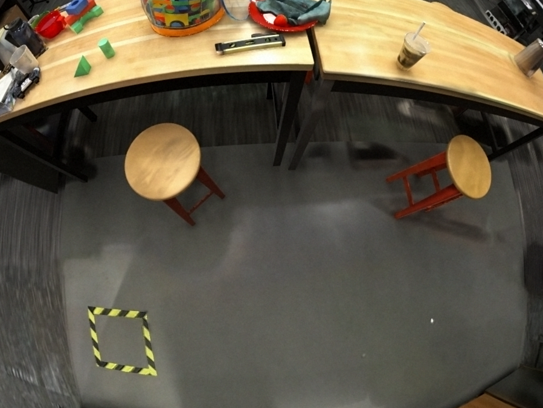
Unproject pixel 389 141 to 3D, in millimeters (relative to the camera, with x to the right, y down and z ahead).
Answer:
(896, -460, 1817)

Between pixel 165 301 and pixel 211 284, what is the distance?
33.0cm

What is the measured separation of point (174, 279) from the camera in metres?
1.556

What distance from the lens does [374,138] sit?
5.952ft

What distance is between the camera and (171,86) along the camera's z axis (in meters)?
0.787

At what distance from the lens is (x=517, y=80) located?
858 millimetres

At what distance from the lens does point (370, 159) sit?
5.832 ft

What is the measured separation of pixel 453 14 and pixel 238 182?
1.671 m

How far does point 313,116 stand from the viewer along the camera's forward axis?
1040 mm

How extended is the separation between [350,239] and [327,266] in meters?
0.227

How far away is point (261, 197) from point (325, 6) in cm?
118.5

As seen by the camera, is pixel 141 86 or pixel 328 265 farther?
pixel 328 265

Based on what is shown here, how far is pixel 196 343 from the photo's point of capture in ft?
4.852

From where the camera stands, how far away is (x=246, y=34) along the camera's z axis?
0.749 metres

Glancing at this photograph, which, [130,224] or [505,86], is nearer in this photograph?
[505,86]

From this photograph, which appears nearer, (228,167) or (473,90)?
(473,90)

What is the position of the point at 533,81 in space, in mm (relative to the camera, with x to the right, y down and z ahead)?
(1567, -695, 887)

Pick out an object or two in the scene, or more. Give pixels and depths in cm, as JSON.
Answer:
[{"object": "translucent cup", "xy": [21, 63], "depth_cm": 59.1}, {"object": "iced drink", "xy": [408, 54], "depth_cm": 68.1}, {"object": "crumpled cloth", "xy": [276, 1], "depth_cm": 74.7}]
